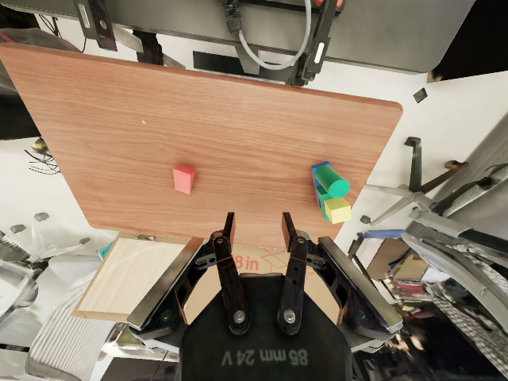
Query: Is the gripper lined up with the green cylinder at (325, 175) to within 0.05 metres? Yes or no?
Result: No
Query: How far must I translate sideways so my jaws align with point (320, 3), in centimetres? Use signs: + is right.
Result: +7.0
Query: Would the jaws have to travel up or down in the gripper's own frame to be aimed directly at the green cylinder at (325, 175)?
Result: up
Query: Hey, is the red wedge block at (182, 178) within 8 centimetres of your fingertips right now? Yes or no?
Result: No
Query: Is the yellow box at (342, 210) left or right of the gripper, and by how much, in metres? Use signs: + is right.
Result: +0.131
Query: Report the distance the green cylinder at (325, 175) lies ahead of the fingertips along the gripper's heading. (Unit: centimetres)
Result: 7.7
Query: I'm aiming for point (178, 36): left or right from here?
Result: left
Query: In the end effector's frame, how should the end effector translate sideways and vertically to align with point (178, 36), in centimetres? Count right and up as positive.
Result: [-11.1, +19.9]
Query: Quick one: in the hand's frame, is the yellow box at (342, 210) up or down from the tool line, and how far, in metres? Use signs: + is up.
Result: -0.028
